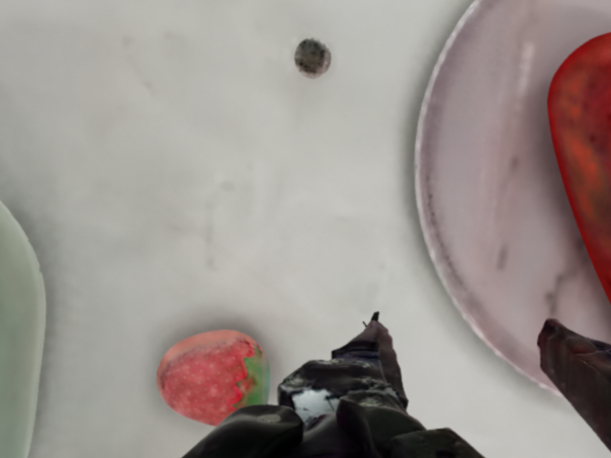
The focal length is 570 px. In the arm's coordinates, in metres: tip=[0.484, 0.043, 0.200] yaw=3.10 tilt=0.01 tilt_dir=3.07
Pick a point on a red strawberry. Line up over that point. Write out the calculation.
Red strawberry: at (208, 364)
Spot straight below the gripper: (424, 264)
Error right in the image: about -0.112 m
Error up in the image: about -0.041 m
Image right, in the arm's axes = (cos(yaw), sin(yaw)) = (cos(3.10), sin(3.10)) = (-0.999, 0.042)
Image up, in the arm's axes = (-sin(yaw), cos(yaw)) = (-0.042, -0.999)
Move = error right * image right + error up * image up = -0.112 * (-0.999, 0.042) + (-0.041) * (-0.042, -0.999) = (0.114, 0.036) m
Target = tip + move = (0.484, 0.043) + (0.114, 0.036) = (0.598, 0.079) m
Length of the move = sqrt(0.114^2 + 0.036^2) = 0.120 m
Lined up before the move (within 0.02 m)? 0.120 >= 0.02, so no
